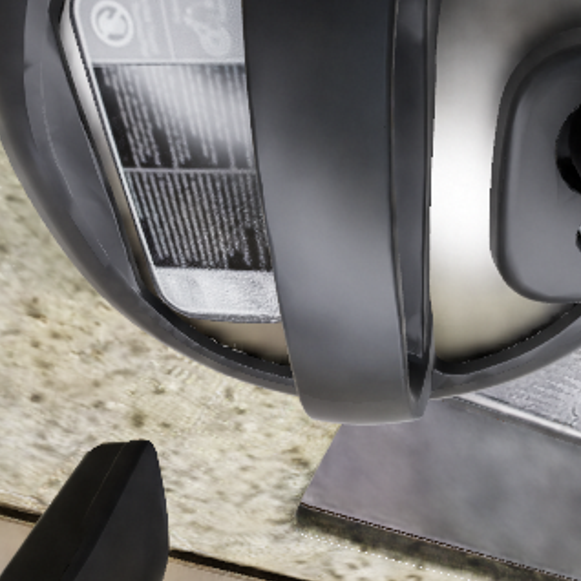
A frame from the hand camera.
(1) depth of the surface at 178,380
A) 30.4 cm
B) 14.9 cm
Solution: A
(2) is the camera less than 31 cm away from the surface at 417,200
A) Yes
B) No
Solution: A
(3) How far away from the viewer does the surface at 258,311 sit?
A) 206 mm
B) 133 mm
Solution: A
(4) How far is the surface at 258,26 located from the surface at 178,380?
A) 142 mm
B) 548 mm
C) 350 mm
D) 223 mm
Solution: D
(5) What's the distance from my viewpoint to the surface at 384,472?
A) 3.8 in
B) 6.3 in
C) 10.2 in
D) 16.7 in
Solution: D
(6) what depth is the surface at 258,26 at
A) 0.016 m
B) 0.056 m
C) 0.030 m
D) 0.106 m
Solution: D
